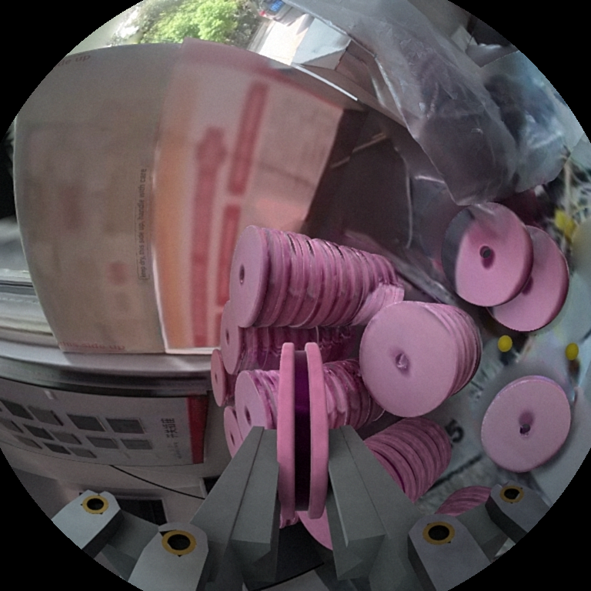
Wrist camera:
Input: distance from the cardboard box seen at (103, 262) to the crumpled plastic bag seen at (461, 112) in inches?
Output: As the crow flies, the cardboard box seen at (103, 262) to the crumpled plastic bag seen at (461, 112) is 19.0 inches.
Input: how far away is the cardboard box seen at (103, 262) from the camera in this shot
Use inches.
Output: From the lens, the cardboard box seen at (103, 262) is about 11.2 inches away.
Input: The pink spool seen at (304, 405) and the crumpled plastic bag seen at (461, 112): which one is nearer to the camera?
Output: In this photo, of the pink spool seen at (304, 405) and the crumpled plastic bag seen at (461, 112), the one closer to the camera is the pink spool.
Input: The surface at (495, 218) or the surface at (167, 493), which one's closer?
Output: Comparing how far the surface at (167, 493) and the surface at (495, 218) are from the camera, the nearer is the surface at (495, 218).
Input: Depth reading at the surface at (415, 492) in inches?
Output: Measured from the camera, the surface at (415, 492) is 4.7 inches away.
